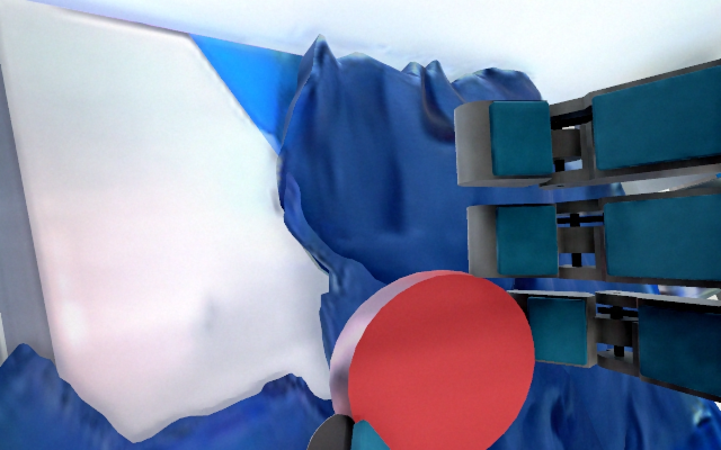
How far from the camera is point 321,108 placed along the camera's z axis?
0.779ft

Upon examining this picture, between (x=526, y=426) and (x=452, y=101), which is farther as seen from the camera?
(x=452, y=101)

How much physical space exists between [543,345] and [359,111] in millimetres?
181

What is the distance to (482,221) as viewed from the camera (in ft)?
0.408

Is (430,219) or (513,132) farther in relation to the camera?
(430,219)

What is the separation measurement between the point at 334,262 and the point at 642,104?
0.505 ft

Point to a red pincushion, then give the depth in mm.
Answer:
(418, 387), 111 mm

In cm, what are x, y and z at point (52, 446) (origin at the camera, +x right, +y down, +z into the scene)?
(-10.3, 7.4, 12.6)

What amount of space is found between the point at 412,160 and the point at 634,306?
0.160 m

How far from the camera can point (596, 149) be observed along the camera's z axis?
110 millimetres

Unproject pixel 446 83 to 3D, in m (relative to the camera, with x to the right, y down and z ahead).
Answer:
(0.079, -0.129, 0.343)

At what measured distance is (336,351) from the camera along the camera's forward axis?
11.1 cm

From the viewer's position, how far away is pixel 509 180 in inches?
4.56

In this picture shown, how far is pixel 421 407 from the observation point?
111 mm

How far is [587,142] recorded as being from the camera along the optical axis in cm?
11.5

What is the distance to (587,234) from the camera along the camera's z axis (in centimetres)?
12.4

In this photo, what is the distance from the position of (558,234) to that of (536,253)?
0.014m

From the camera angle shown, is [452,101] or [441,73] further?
[441,73]
